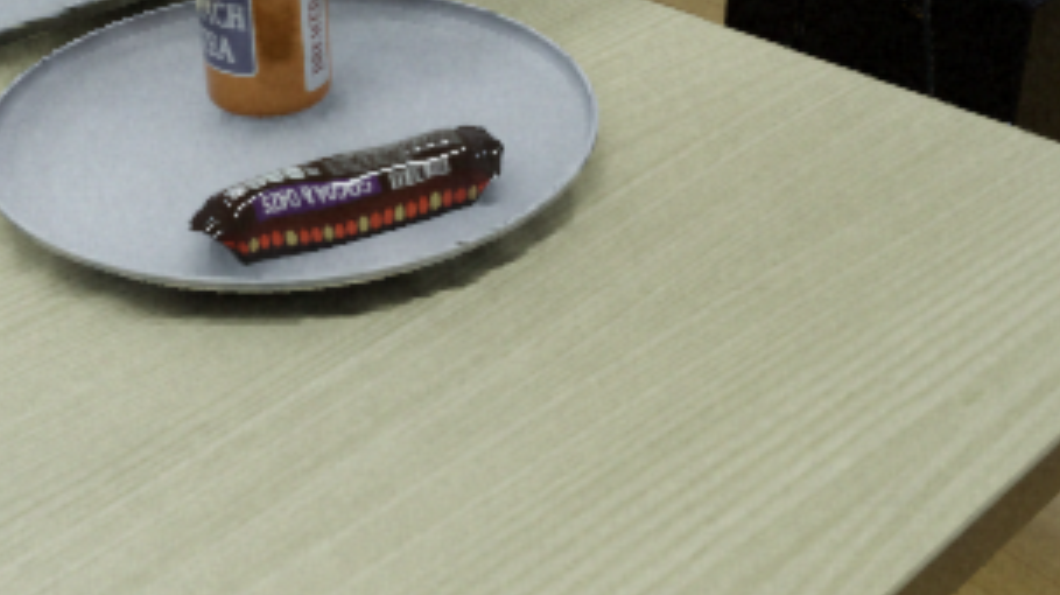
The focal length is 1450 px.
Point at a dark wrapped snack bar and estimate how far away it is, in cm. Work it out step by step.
Pixel: (351, 183)
Opposite edges: (203, 233), (499, 159)
Span in pixels = sqrt((499 - 203)^2 + (233 - 159)^2) = 305 px
Real span ≈ 12.3 cm
Distance from the camera = focal length * real span / span in pixels = 1450 * 12.3 / 305 = 58.5 cm
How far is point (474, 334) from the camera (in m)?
0.505
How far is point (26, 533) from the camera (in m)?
0.431
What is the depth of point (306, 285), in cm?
50.9
